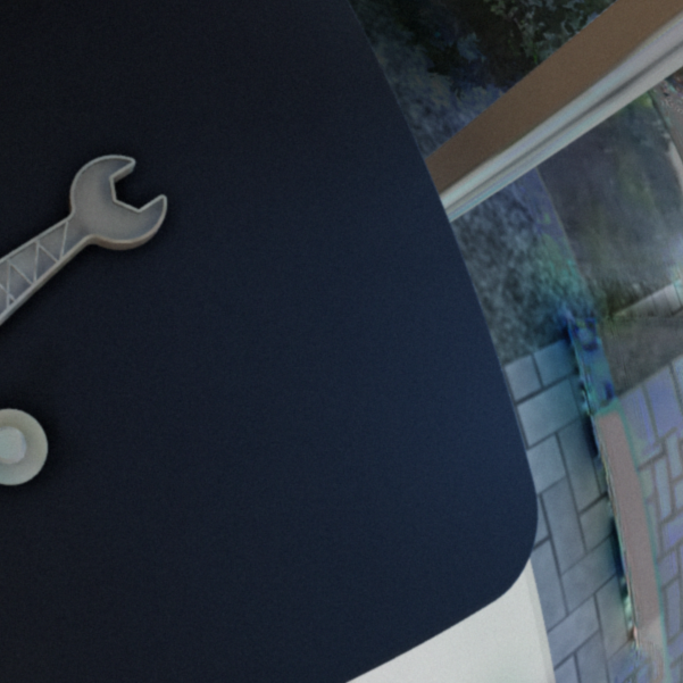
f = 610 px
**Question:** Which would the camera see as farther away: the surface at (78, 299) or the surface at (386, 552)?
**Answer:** the surface at (386, 552)

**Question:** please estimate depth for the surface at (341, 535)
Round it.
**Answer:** roughly 31 cm

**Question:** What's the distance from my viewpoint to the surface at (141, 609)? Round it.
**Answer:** roughly 26 cm

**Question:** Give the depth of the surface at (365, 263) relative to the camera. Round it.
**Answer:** roughly 36 cm

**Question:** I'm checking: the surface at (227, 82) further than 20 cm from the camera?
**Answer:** yes

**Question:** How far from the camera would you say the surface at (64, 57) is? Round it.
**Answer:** roughly 30 cm

